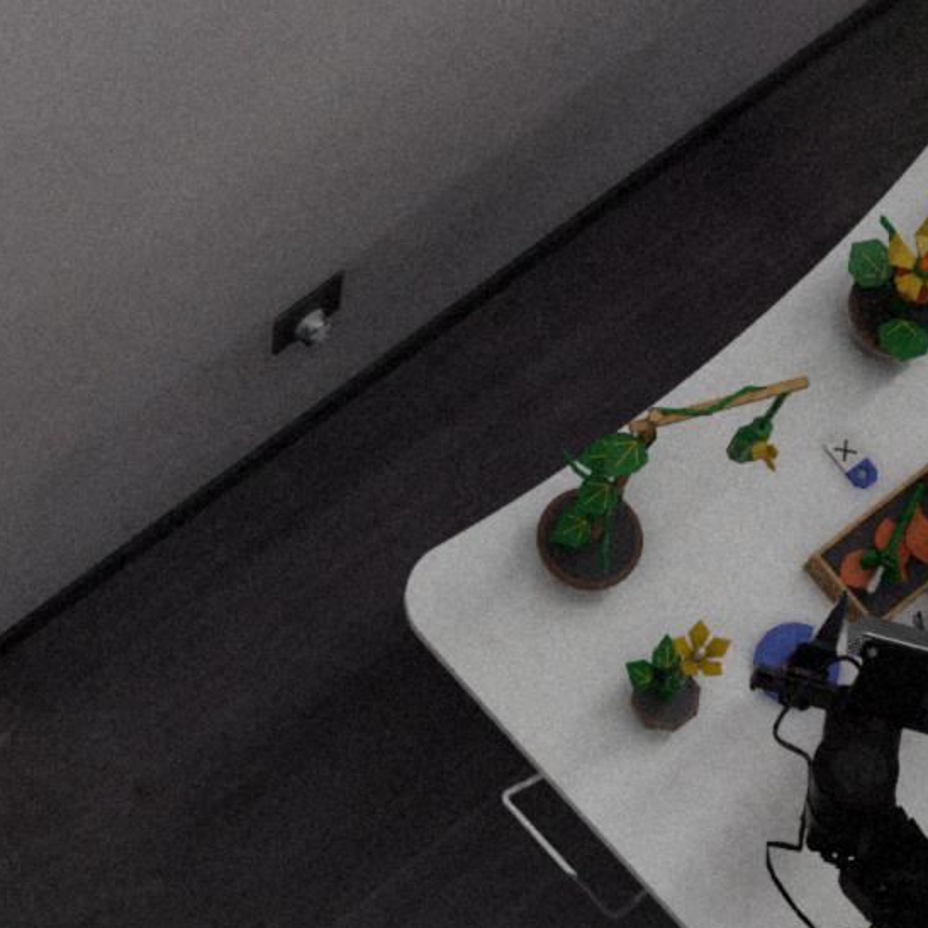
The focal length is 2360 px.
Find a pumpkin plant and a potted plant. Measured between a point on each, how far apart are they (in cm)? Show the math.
Pumpkin plant: pixel (886, 323), depth ≈ 197.3 cm
Potted plant: pixel (652, 682), depth ≈ 186.0 cm
Gap in the image plane ≈ 35.5 cm
Depth gap = 197.3 - 186.0 = 11.3 cm
Distance = √(gap in the image plane² + depth gap²) = √(35.5² + 11.3²) = 37.3 cm
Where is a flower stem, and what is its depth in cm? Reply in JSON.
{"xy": [889, 570], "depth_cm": 195.9}
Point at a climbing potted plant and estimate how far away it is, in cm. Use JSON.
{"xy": [603, 545], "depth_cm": 180.8}
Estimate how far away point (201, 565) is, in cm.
257.6
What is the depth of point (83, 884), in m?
2.45
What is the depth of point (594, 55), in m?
2.29
